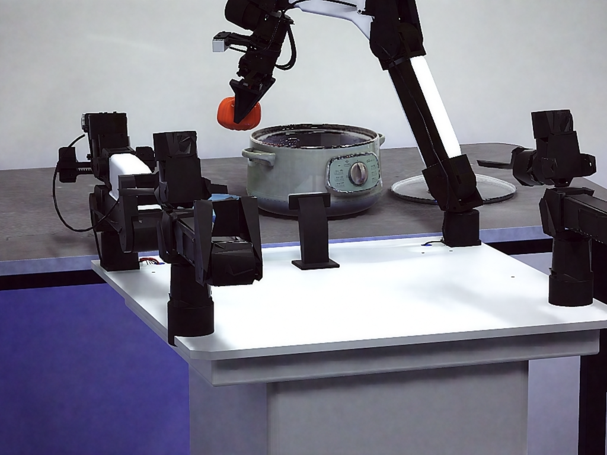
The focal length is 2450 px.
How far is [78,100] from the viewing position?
4904mm

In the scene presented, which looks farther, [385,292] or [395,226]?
[395,226]

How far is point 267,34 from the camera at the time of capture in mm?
4348

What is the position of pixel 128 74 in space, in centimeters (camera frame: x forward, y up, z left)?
(492.1, 30.7, 35.0)

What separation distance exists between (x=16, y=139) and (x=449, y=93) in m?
0.914

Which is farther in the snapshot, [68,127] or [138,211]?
[68,127]

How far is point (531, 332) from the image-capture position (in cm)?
359.0

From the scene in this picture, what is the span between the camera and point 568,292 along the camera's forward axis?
3708 mm

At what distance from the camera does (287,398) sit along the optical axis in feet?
11.750

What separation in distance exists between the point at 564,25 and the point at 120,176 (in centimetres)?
165.4

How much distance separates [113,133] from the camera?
4045mm

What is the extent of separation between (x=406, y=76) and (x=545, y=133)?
0.503 metres

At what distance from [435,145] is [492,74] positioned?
3.250 ft

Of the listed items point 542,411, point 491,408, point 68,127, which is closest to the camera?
point 491,408

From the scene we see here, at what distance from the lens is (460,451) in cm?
368.0

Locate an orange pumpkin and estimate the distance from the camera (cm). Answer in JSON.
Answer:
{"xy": [224, 121], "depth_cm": 439.0}

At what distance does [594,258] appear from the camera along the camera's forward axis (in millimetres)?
4501

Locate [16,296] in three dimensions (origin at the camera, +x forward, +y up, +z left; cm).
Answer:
(495.4, -13.9, 57.9)
